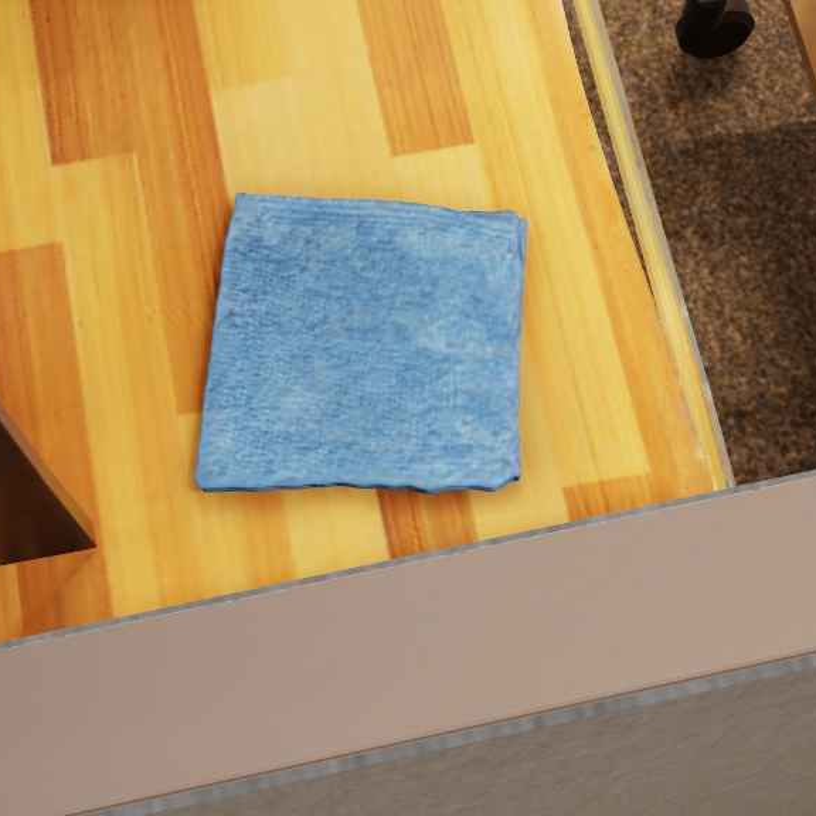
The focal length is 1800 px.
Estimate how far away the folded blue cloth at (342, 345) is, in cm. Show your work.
Actual size ≈ 10.3 cm
Endpoints: (211, 342), (521, 351)
Size in pixels = √((521 − 211)² + (351 − 342)²) = 310 px
Depth = focal length × actual size ÷ size in pixels = 1800 × 10.3 ÷ 310 = 59.8 cm
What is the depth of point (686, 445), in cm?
59.1
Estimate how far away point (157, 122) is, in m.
0.641
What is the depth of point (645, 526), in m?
0.321
